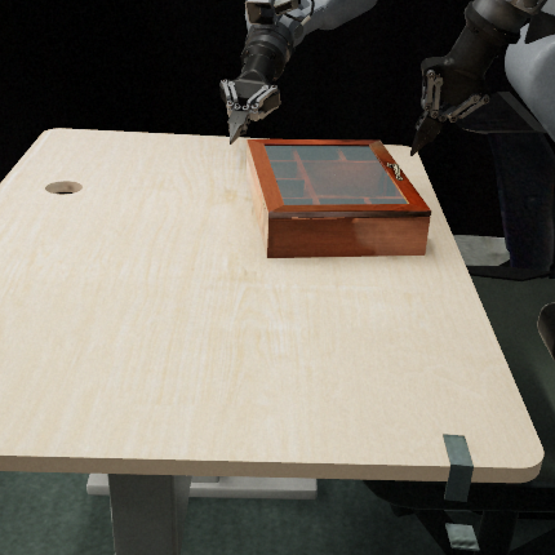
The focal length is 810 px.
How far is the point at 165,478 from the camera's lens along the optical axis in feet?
2.440

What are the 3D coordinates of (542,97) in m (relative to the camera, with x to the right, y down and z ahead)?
(0.428, -0.290, 1.301)

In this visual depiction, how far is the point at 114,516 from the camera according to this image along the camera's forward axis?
30.19 inches

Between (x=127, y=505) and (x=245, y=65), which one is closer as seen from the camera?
(x=127, y=505)

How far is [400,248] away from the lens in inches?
38.19

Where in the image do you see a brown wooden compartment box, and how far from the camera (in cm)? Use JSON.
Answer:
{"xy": [315, 200], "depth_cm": 97.2}

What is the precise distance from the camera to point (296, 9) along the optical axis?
52.11 inches

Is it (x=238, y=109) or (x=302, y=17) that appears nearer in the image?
(x=238, y=109)

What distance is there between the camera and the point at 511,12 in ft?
2.956

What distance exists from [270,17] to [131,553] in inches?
32.39

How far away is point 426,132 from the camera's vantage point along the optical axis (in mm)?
1017

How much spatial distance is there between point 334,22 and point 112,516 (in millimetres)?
944

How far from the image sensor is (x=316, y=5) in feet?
4.445

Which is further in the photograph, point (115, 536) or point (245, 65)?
point (245, 65)

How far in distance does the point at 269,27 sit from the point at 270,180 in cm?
37.9

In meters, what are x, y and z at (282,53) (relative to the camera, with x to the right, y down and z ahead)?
(0.008, -0.347, 1.277)

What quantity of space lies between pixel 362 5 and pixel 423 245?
0.629m

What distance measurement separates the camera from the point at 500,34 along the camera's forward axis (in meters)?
0.910
